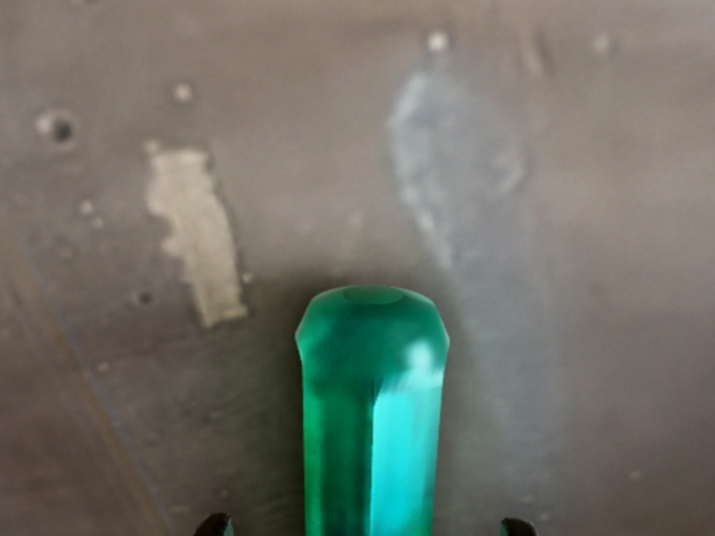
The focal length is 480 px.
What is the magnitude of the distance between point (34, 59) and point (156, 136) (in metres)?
0.026

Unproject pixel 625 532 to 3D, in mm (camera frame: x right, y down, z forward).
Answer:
(59, 58, 109)

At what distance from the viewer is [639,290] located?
0.096 m

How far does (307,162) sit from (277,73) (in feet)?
0.055

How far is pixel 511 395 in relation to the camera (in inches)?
3.98

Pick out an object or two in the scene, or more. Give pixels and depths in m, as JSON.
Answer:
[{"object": "green screwdriver", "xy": [384, 374], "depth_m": 0.070}]

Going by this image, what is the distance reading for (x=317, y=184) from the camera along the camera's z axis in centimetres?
9.1

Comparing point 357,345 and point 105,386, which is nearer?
point 357,345

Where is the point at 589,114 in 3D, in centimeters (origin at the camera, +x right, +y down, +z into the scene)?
(4.1, -2.8, 8.8)

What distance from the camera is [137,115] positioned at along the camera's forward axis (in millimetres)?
88

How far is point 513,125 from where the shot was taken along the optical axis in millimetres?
88

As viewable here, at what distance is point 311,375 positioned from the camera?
0.076 metres

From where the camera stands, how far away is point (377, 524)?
0.078 metres

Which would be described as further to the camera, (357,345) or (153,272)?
(153,272)

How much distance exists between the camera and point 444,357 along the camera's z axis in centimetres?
7.6

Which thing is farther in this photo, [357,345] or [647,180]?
[647,180]

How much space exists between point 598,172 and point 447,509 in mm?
78

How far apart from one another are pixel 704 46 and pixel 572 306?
5.0cm
